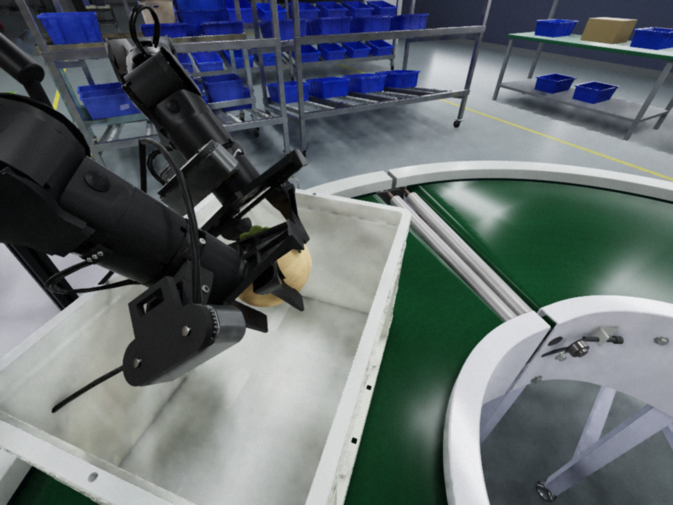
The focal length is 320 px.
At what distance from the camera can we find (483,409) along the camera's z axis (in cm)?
86.4

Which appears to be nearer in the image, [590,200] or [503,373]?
[503,373]

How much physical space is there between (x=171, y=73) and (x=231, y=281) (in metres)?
0.236

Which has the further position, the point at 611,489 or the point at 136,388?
the point at 611,489

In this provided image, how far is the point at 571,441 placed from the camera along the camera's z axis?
1188 mm

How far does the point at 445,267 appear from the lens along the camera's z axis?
2.320ft

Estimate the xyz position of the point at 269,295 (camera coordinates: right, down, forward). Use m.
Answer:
(-0.066, 0.042, 0.318)

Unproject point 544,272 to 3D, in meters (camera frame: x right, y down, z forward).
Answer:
(0.448, 0.043, 0.698)

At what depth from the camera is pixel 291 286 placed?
32.1 centimetres

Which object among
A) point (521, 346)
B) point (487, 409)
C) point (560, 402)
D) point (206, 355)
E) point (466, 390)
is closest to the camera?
point (206, 355)

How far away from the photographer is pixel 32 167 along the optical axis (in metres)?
0.162

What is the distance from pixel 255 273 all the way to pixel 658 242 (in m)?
0.991

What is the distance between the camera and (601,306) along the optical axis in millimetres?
578

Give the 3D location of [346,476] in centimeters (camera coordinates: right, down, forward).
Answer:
(1.3, 27.5, 39.8)

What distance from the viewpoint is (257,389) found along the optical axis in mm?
488

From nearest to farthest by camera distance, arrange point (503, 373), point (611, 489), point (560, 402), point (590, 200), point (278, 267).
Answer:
point (278, 267) < point (503, 373) < point (590, 200) < point (611, 489) < point (560, 402)

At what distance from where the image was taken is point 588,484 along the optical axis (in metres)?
1.087

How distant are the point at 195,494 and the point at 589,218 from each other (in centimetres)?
103.4

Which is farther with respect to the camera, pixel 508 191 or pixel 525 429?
pixel 525 429

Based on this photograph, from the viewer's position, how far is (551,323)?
0.604m

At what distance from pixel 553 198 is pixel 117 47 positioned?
1.064 m

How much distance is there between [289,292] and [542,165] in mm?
1036

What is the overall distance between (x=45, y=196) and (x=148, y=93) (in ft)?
0.722
